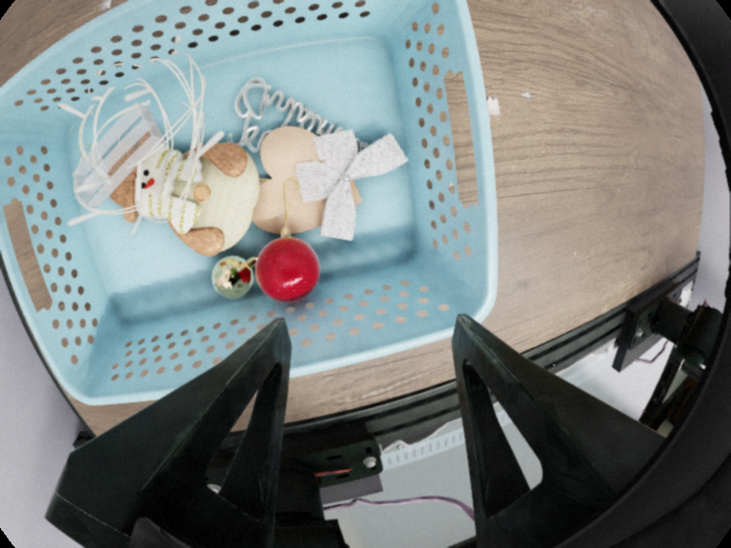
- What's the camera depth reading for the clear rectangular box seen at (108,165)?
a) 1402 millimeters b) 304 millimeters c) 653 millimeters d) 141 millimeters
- d
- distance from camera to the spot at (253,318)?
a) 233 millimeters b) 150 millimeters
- a
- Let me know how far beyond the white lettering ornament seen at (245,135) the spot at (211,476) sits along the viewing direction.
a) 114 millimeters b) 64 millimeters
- b
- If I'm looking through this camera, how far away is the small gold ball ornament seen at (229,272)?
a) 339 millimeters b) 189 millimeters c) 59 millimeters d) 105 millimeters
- b
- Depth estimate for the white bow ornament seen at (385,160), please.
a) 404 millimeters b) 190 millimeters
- b
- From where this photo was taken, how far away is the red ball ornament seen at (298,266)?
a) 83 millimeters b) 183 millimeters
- b
